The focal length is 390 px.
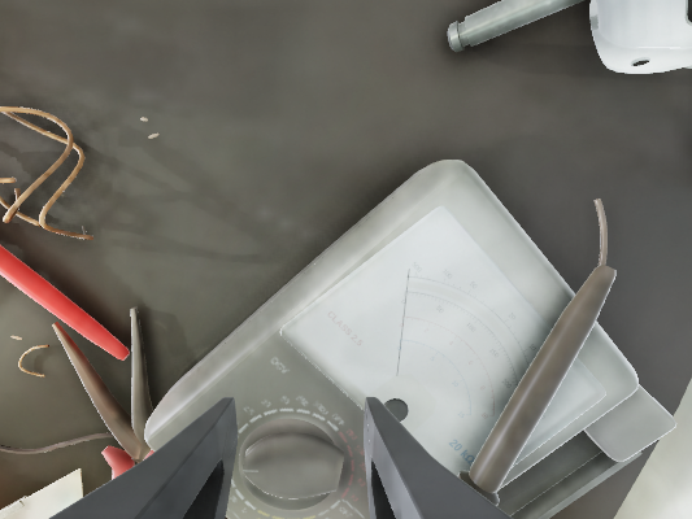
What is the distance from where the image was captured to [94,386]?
6.47 inches

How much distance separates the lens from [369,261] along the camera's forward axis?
0.409 ft

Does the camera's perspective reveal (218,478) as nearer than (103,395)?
Yes

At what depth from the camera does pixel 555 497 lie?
0.153 m

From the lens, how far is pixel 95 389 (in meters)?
0.165

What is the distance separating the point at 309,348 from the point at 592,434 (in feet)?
0.350

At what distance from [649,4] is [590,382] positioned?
0.114m

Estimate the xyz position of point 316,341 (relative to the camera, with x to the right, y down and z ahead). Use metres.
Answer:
(-0.010, 0.027, 0.128)

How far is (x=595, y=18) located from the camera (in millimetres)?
145

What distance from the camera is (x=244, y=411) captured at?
13.4cm

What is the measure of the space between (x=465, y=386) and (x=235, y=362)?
79 mm

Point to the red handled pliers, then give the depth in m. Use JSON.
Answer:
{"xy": [105, 404], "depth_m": 0.166}

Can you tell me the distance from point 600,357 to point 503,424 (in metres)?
0.040

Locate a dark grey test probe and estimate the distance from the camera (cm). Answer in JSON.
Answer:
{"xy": [526, 400], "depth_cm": 12.5}

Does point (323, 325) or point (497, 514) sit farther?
point (323, 325)

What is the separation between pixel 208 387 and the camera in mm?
132

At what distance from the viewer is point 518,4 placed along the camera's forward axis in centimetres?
13.6

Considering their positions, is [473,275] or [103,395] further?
[103,395]

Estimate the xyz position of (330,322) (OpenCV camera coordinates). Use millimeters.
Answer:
(-5, 21, 127)
